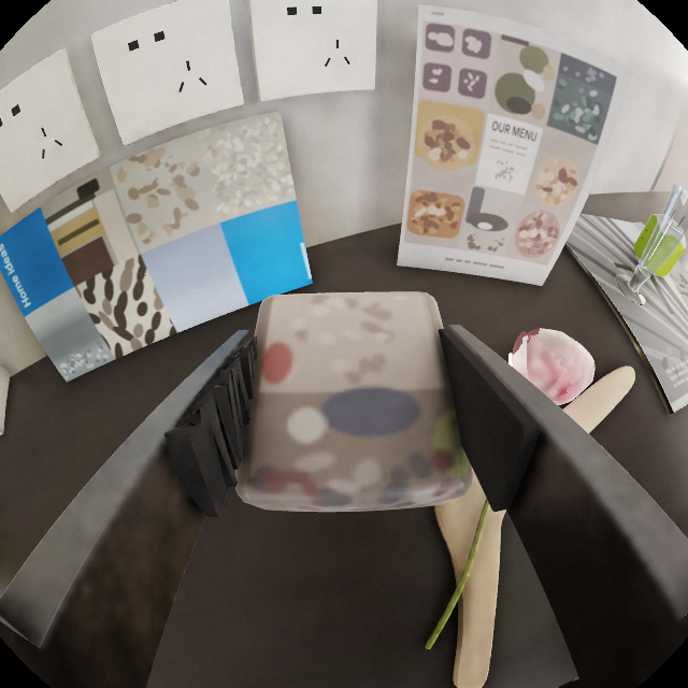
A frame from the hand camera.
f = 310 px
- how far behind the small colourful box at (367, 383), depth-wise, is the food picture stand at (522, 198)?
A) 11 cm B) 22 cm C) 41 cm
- A
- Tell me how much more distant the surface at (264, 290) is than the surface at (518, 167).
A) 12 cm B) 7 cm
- B
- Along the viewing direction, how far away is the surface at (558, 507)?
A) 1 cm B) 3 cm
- B
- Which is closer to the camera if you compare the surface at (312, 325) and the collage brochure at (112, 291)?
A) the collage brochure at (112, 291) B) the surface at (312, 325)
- B
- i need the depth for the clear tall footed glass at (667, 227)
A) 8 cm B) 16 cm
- B
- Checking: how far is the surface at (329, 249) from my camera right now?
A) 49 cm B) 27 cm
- B
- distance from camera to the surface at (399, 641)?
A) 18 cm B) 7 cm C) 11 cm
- C
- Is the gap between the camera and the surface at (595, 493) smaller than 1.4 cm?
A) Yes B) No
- B
